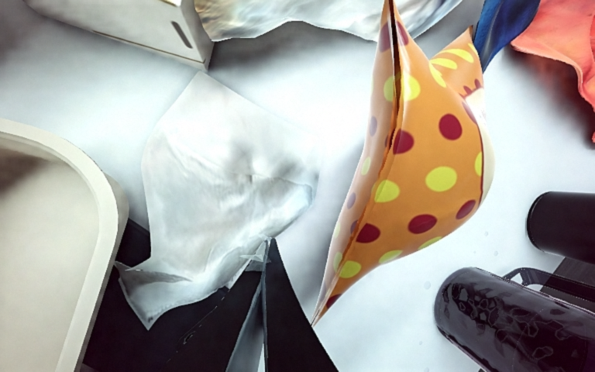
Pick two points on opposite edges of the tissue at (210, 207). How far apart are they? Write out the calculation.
Physical size ≈ 16.0 cm
Opposite edges: (144, 325), (265, 110)
Size in the image = √((265 - 144)² + (325 - 110)²) = 247 px
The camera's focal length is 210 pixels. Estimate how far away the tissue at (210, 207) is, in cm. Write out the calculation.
Depth = focal length × physical size / size in the image = 210 × 16.0 / 247 = 13.6 cm
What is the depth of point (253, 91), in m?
0.15
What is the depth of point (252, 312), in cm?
7.0
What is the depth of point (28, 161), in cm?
11.8
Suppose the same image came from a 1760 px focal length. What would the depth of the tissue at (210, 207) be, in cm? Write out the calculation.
Depth = focal length × physical size / size in the image = 1760 × 16.0 / 247 = 114.0 cm
